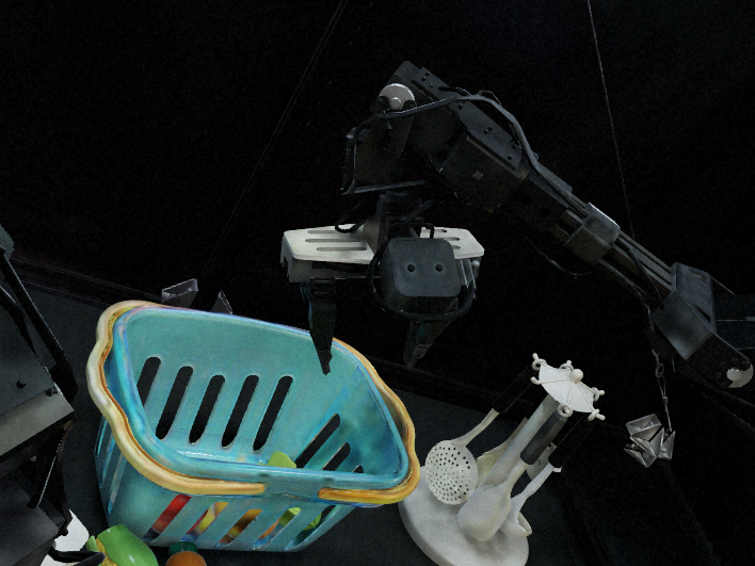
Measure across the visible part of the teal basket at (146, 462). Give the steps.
Actual size ≈ 19.4 cm
Edge pixels: (245, 550), (259, 319)
Size in the image = √((259 - 245)² + (550 - 319)²) = 231 px
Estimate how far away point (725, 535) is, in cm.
126.7
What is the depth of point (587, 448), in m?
1.312
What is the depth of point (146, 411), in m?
0.940
